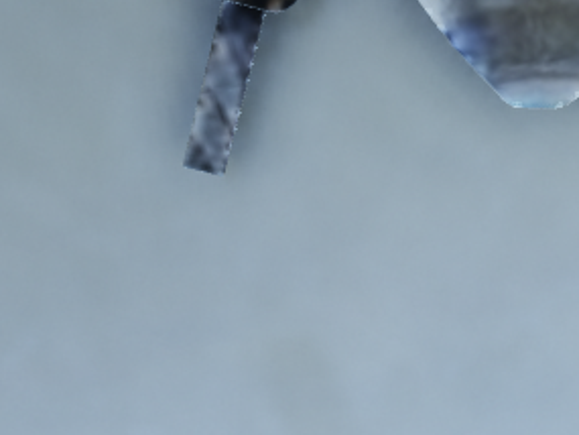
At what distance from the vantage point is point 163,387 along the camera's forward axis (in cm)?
20.3

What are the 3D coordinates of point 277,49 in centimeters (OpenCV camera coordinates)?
(-0.1, -2.1, 16.0)

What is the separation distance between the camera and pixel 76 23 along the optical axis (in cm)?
16.1

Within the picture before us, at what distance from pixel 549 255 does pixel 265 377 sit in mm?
50

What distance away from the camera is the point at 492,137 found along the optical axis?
0.542 feet

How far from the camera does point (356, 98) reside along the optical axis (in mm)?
164

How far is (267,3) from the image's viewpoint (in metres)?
0.148

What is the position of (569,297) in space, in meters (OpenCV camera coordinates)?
(0.040, 0.012, 0.182)

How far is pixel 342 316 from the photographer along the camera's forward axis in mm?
189

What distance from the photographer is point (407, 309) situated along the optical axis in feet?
0.614

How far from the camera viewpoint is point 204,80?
0.524ft

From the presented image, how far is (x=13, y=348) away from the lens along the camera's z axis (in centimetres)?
20.1

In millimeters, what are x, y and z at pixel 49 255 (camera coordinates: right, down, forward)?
(-33, 5, 188)
